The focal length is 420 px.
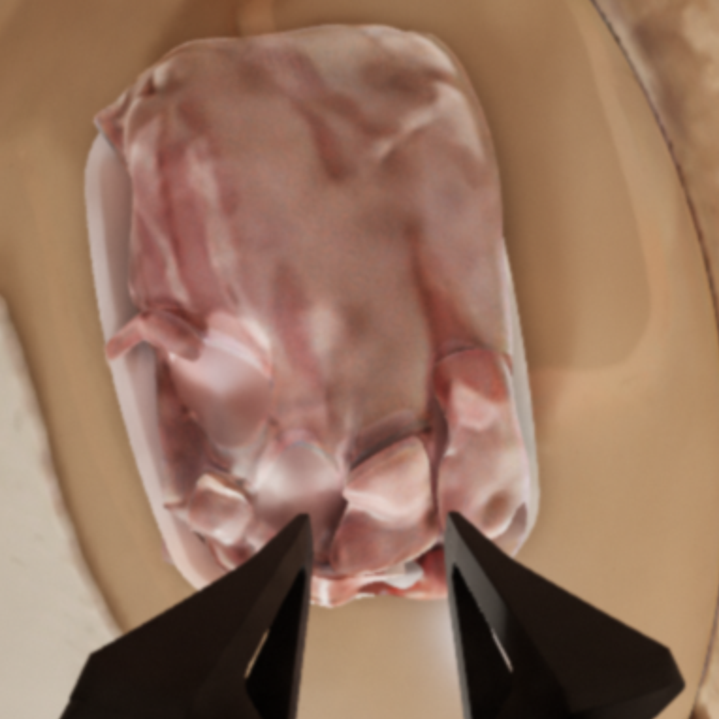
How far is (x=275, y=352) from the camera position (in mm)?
111

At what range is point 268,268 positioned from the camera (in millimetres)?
105

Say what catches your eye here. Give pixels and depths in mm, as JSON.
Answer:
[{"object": "white tray", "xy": [194, 565], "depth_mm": 139}]

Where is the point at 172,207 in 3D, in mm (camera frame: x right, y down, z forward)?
(-52, -43, 105)

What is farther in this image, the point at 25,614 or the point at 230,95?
the point at 25,614

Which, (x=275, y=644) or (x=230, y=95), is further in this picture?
(x=230, y=95)

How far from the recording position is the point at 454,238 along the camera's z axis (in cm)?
12.1

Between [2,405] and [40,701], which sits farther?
[40,701]

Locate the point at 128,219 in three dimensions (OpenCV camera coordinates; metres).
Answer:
(-0.085, -0.054, 0.136)

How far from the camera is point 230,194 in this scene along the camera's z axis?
0.333ft

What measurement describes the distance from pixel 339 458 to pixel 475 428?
42 millimetres

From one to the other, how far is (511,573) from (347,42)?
0.162m

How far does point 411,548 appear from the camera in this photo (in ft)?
0.418

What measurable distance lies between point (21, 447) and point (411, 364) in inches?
6.87

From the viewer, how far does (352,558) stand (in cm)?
12.1

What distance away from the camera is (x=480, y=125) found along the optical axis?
122 millimetres

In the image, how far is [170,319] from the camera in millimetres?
113

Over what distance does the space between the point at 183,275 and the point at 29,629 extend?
0.236m
